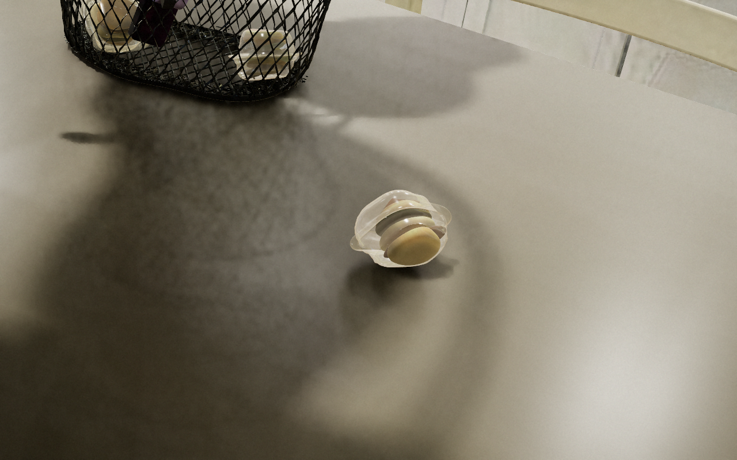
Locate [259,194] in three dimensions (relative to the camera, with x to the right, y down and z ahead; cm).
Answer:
(-5.6, -1.8, 56.2)

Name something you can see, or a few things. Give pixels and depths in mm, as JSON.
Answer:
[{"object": "wrapped sweet", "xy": [397, 242], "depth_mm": 502}, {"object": "black wire basket", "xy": [86, 45], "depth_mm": 687}]

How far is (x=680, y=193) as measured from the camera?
2.151 ft

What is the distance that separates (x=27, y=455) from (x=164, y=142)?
0.852 ft

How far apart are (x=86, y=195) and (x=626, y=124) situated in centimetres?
38.0

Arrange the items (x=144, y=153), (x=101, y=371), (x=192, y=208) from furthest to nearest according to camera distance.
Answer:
(x=144, y=153) → (x=192, y=208) → (x=101, y=371)

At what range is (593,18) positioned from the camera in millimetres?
1032

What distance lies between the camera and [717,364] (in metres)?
0.493

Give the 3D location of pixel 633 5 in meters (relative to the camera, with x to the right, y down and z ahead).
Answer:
(0.245, -0.207, 1.012)

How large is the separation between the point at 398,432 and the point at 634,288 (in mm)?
183

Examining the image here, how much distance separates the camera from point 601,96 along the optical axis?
2.569 feet

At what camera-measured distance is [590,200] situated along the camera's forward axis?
62.5 centimetres

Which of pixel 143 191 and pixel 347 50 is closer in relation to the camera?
pixel 143 191

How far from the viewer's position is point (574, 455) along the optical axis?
41.8 centimetres

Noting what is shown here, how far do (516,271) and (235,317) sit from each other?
0.492 ft

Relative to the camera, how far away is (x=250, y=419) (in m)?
0.404

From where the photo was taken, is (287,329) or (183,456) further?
(287,329)

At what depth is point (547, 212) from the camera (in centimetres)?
60.1
